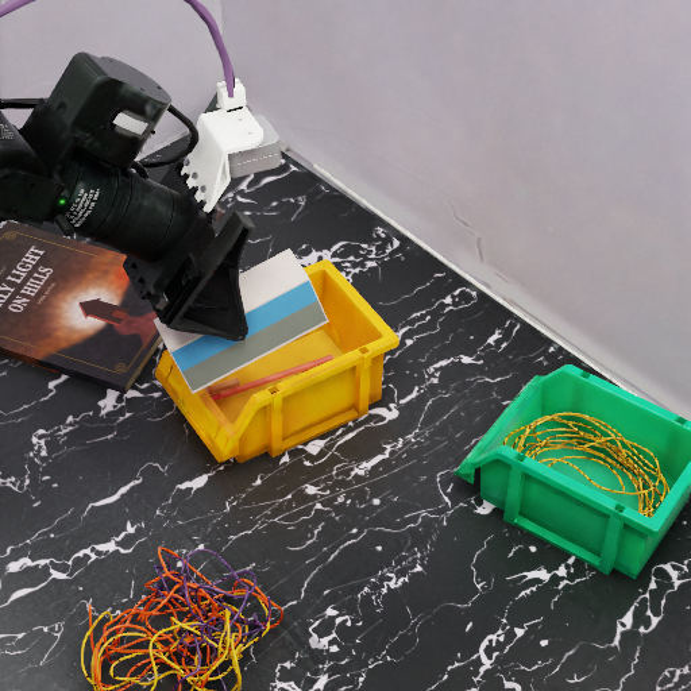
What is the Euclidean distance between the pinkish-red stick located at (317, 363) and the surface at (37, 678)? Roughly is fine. 0.4 m
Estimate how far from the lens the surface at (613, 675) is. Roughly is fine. 1.2 m
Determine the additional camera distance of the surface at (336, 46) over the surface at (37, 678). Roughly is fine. 0.3 m
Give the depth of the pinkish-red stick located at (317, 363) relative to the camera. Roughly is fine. 1.4 m
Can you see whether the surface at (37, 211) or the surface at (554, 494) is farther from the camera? The surface at (554, 494)
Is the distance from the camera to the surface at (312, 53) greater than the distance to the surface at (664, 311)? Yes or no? Yes
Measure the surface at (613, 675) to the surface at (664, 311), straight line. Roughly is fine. 0.3 m
